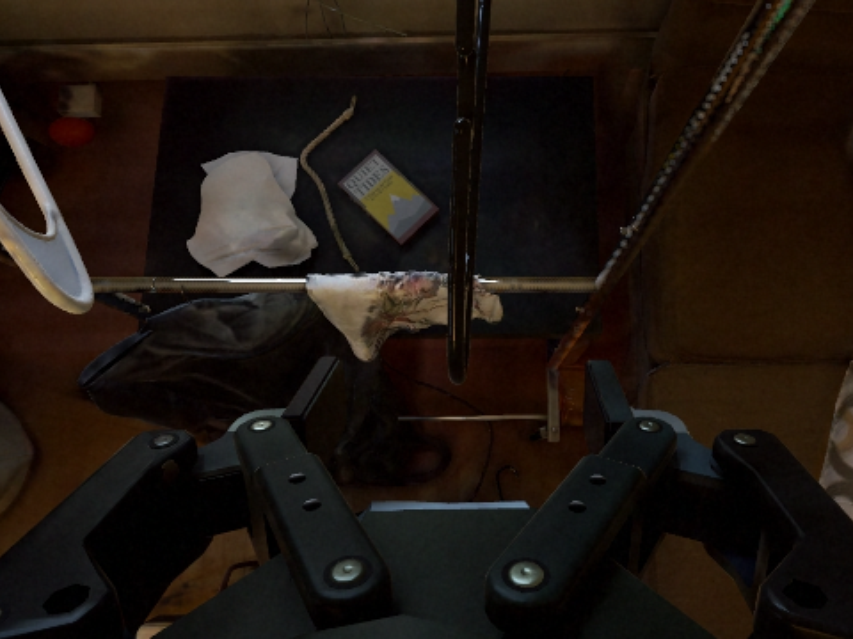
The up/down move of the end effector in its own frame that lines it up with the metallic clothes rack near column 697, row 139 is 4.2 centimetres up.
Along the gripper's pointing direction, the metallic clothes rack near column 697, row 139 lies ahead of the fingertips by 30.4 centimetres.
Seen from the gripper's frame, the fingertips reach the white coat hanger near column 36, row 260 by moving 18.1 centimetres left, 1.2 centimetres up and 8.9 centimetres forward.
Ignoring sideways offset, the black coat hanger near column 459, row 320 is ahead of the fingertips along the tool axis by 6.3 centimetres.
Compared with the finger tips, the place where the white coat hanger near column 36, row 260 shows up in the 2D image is higher.
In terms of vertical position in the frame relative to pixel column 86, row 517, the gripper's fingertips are further up.
